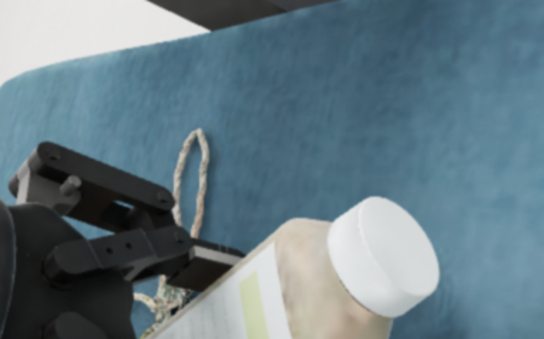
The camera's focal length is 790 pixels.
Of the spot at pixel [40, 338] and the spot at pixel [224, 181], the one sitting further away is the spot at pixel [224, 181].
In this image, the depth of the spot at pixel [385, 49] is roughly 42.0 centimeters.
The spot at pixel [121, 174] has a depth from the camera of 32.0 centimeters.
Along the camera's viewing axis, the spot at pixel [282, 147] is 46.8 centimeters out.
